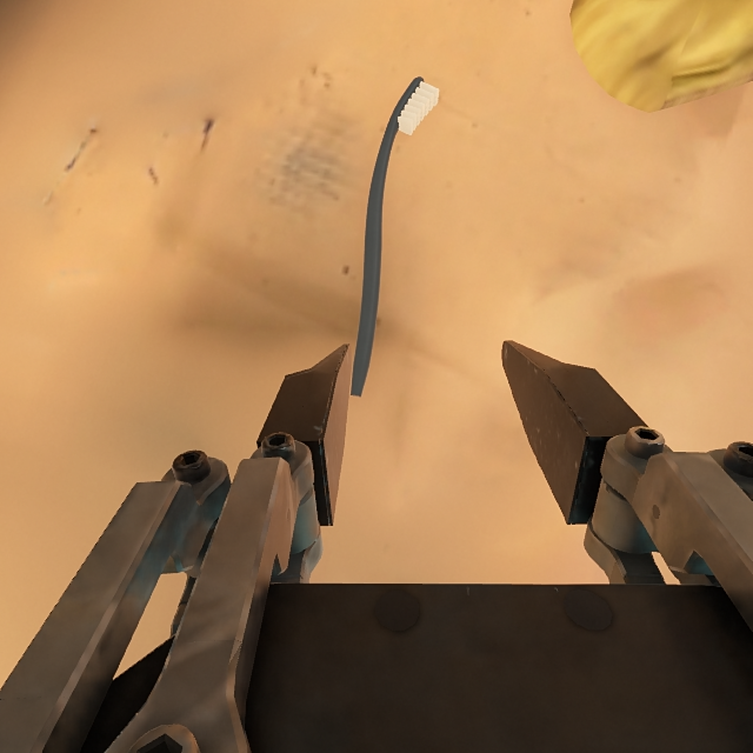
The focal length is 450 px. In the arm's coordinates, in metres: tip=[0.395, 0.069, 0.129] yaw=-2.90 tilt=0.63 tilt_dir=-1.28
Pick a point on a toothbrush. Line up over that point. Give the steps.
Toothbrush: pixel (422, 95)
Spot straight below the gripper: (419, 388)
Offset right in the picture ~ 0.007 m
Offset up in the picture ~ 0.158 m
Picture right, in the arm's axes = (cos(yaw), sin(yaw)) = (cos(-2.90), sin(-2.90)) = (-0.971, -0.239)
Picture up, in the arm's axes = (-sin(yaw), cos(yaw)) = (0.239, -0.971)
Move = offset right * picture right + offset up * picture up = 0.007 * (-0.971, -0.239) + 0.158 * (0.239, -0.971) = (0.031, -0.155) m
Goal = tip + move = (0.395, 0.069) + (0.031, -0.155) = (0.426, -0.086) m
Length of the move = sqrt(0.031**2 + (-0.155)**2) = 0.158 m
Lined up already (within 0.02 m)? 0.158 >= 0.02, so no
